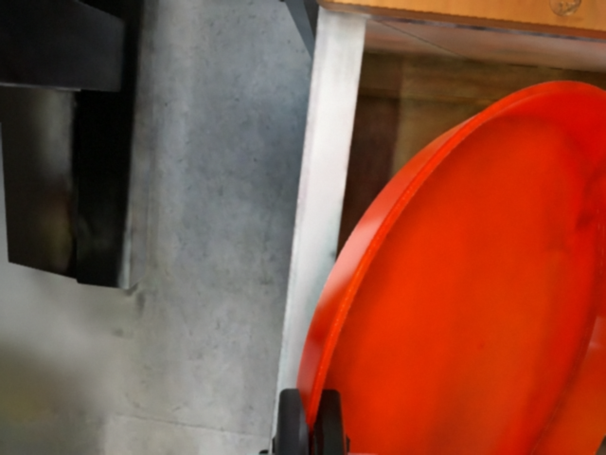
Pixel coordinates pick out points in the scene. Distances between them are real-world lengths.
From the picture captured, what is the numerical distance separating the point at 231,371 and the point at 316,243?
65.9cm

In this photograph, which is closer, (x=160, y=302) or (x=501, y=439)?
(x=501, y=439)

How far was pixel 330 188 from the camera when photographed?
0.524 feet

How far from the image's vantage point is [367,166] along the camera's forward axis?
0.774ft

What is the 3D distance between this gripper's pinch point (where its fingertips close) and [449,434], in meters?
0.075

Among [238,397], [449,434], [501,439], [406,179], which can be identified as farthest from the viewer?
[238,397]

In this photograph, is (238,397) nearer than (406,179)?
No

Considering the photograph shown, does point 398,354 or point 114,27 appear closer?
point 398,354

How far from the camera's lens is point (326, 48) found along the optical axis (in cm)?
15.2

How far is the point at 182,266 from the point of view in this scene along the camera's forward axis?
757mm

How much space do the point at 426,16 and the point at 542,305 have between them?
0.132m

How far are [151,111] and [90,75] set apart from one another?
136mm

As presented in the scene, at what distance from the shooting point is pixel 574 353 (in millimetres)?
250

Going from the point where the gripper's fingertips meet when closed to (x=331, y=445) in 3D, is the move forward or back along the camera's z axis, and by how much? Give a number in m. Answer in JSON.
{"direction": "back", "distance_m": 0.030}

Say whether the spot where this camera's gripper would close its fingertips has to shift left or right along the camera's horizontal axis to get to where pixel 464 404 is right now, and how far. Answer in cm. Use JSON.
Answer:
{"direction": "right", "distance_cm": 5.7}

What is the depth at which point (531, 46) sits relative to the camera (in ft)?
0.552

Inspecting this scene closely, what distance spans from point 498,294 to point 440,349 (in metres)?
0.032

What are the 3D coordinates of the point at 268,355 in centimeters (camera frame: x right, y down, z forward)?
(-4.8, 17.7, 77.7)

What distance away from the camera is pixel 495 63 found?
21.8 cm

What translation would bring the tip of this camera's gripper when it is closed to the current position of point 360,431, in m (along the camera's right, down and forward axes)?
(0.016, 0.010, 0.020)

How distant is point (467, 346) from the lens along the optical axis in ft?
0.646

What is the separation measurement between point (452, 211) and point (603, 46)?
61 millimetres

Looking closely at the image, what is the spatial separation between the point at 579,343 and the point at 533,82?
11.7 cm

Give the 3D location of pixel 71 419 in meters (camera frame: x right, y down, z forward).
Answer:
(-0.333, 0.275, 0.811)

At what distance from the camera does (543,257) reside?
0.702 ft

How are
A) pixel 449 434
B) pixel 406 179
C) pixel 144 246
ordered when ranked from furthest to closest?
pixel 144 246
pixel 449 434
pixel 406 179

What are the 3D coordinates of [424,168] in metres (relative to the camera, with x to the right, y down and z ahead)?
(0.029, -0.014, 0.135)
